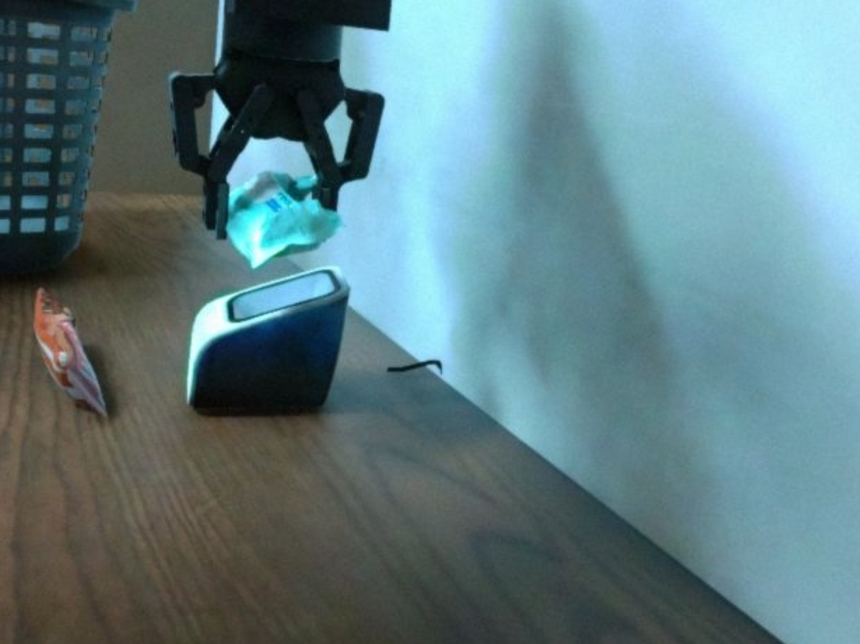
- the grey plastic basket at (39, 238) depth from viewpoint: 0.973 m
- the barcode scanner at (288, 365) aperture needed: 0.107 m
